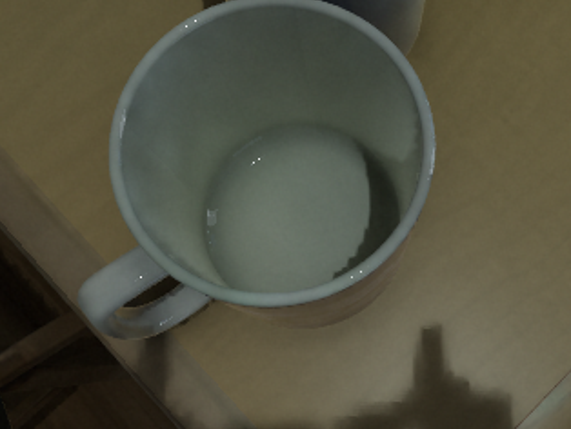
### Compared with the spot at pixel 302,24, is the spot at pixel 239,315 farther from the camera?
yep

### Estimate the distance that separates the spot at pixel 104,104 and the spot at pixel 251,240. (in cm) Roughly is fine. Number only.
8

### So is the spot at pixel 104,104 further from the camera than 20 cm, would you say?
yep

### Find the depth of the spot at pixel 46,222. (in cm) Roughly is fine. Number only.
25

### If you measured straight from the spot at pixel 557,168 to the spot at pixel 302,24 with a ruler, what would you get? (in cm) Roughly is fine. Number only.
12

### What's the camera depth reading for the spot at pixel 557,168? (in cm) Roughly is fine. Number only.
24

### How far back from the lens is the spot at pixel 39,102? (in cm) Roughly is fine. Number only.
27

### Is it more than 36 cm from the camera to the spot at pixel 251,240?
nope

